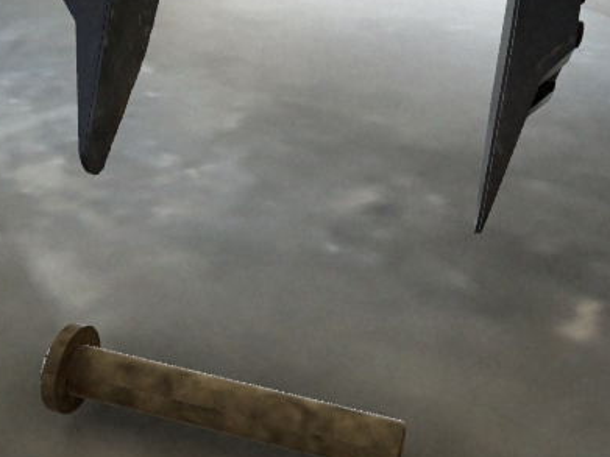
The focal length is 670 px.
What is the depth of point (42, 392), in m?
0.118
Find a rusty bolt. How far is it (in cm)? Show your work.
Pixel: (278, 414)
Endpoints: (43, 361), (402, 451)
Span in the image = sqrt((402 - 43)^2 + (451 - 361)^2) = 370 px
Actual span: about 6.4 cm
Distance = focal length * actual span / span in the image = 670 * 6.4 / 370 = 11.6 cm
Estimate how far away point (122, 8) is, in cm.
14.2
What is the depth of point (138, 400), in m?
0.119
